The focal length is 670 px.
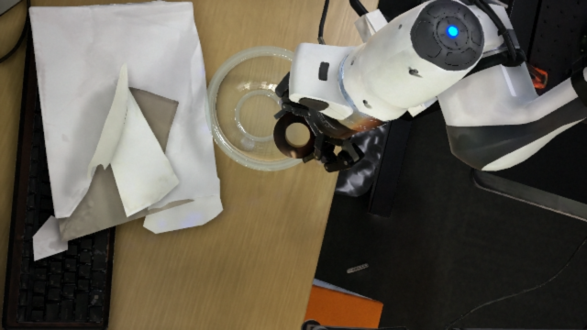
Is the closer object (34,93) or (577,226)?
(34,93)

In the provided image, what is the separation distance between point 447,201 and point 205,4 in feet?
3.426

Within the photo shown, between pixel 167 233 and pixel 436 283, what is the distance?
40.54 inches

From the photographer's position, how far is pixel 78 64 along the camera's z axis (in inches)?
35.97

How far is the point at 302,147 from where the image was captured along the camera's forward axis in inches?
35.78

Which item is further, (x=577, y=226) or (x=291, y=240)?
(x=577, y=226)

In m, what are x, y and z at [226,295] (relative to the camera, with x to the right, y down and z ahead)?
(-0.100, 0.193, 0.986)

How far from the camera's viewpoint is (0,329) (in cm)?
92.0

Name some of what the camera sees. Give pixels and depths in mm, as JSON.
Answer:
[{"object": "black cable", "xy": [19, 43], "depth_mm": 947}, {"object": "folded paper packaging", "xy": [146, 125], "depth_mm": 929}]

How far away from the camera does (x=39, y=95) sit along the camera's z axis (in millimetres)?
895

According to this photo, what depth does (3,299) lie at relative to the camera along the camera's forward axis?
0.924m

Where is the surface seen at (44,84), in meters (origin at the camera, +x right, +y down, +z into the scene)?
(-0.335, -0.108, 0.896)

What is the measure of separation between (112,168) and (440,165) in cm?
113.9

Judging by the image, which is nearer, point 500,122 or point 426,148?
point 500,122

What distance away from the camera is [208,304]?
3.214 ft

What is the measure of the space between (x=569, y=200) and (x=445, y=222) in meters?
0.744

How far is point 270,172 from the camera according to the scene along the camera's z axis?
3.328 feet

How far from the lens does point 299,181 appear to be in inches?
40.26
